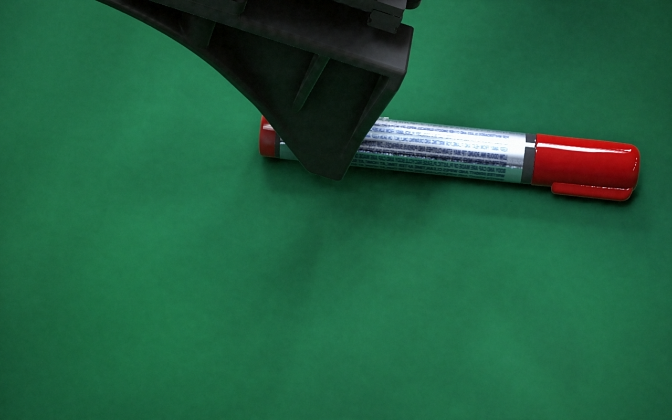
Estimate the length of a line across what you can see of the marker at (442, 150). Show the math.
Physical size ≈ 1.7 cm
Opposite edges: (440, 175), (446, 125)
Size in pixels = √((446 - 440)² + (175 - 125)²) = 50 px
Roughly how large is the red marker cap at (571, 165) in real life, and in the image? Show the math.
Physical size ≈ 3.5 cm
Opposite edges: (534, 162), (638, 173)
Size in pixels = √((638 - 534)² + (173 - 162)²) = 105 px
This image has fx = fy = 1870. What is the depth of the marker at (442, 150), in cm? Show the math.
Depth = focal length × physical size / size in pixels = 1870 × 1.7 / 50 = 63.6 cm
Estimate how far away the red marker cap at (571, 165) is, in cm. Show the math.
Depth = focal length × physical size / size in pixels = 1870 × 3.5 / 105 = 62.3 cm
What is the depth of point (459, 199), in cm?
63.1
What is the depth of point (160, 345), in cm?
58.6
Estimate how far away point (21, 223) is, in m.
0.618
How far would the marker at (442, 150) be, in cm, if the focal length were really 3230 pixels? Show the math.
Depth = focal length × physical size / size in pixels = 3230 × 1.7 / 50 = 109.8 cm
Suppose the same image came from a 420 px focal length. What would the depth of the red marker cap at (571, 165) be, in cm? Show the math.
Depth = focal length × physical size / size in pixels = 420 × 3.5 / 105 = 14.0 cm
